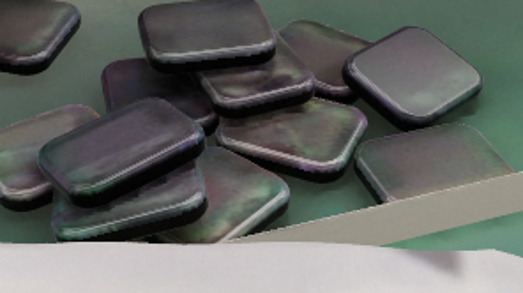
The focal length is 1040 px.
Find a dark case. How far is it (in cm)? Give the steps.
Pixel: (234, 41)
Endpoints: (141, 41), (271, 28)
Span in the image = sqrt((271 - 141)**2 + (41 - 28)**2) = 131 px
Actual span ~ 4.5 cm
Depth = focal length * actual span / span in the image = 1040 * 4.5 / 131 = 35.7 cm
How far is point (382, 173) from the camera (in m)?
0.33
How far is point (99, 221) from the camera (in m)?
0.29
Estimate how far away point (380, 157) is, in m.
0.33
